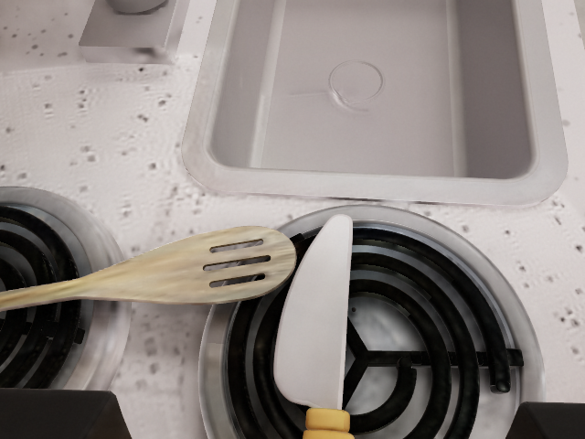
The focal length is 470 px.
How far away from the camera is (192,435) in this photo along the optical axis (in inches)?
7.11

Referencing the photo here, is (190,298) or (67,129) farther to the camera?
(67,129)

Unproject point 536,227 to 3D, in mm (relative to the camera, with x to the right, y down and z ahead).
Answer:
(109, 3, 208)

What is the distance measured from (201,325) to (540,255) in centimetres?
14.9

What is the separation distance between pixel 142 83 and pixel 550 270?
225mm

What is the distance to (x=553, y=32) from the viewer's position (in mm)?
255

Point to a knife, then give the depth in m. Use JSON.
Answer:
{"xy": [325, 271], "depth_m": 0.181}

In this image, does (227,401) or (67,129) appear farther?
(67,129)

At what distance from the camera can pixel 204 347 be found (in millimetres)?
182

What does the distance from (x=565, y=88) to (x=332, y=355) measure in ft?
0.610

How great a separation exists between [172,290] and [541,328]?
0.149 m

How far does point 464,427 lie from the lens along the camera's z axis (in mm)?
159

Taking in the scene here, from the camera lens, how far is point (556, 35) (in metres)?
0.254

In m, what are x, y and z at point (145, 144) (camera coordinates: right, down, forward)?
(-0.076, -0.039, 0.241)

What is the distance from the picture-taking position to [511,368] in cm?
17.3

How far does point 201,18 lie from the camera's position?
278 mm

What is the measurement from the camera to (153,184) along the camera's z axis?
23.1 cm

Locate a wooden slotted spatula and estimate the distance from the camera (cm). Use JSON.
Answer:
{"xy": [186, 281], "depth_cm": 18.5}

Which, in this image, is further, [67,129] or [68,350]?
[67,129]
